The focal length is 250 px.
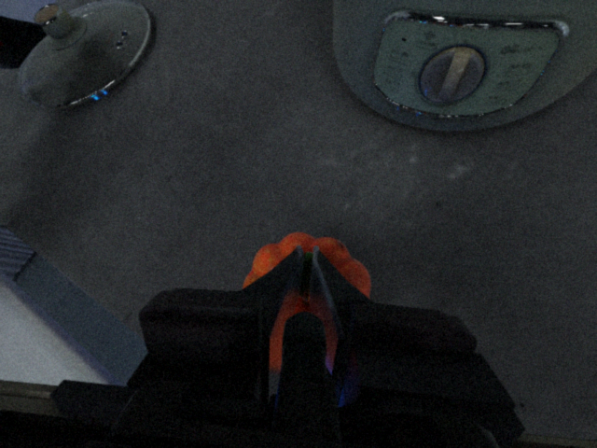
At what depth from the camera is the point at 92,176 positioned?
1.045ft

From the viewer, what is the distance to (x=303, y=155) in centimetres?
27.6

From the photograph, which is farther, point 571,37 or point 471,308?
point 471,308

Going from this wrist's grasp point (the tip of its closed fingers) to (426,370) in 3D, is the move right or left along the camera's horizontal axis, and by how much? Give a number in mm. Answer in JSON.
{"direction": "right", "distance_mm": 22}

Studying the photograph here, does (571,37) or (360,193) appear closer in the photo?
(571,37)

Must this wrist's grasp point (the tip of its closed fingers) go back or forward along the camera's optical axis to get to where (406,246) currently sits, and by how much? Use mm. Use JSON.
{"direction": "forward", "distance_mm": 91}

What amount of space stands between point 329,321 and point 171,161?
0.302 m

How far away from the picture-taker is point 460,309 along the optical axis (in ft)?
0.668

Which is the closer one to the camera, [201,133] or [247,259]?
[247,259]

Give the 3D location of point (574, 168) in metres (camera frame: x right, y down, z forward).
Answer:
(0.251, -0.050, 0.224)

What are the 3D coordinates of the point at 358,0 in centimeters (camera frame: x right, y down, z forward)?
(4.5, -16.9, 18.6)

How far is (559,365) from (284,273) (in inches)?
9.07

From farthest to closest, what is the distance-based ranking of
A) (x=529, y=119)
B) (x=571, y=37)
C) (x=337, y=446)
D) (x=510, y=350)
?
(x=529, y=119)
(x=510, y=350)
(x=571, y=37)
(x=337, y=446)

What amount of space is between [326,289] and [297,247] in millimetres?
43

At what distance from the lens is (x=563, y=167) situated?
0.226 meters

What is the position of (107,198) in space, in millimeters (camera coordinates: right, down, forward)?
(-235, -32, 303)

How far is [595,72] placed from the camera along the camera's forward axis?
9.86 inches

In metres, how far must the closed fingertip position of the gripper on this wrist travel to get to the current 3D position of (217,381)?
0.085

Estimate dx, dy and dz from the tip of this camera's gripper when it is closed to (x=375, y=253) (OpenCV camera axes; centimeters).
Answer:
(6.7, 0.9, 9.3)

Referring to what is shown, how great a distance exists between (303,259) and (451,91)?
0.528 feet

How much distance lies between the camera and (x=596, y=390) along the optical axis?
0.174 m

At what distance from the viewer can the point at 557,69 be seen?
0.566 ft

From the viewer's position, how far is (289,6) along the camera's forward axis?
36.2 cm

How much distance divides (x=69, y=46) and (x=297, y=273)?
51.1cm

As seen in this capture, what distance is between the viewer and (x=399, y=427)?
1.79 inches

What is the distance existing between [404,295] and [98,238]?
0.335 m

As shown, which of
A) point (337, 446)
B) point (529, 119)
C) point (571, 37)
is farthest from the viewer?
point (529, 119)
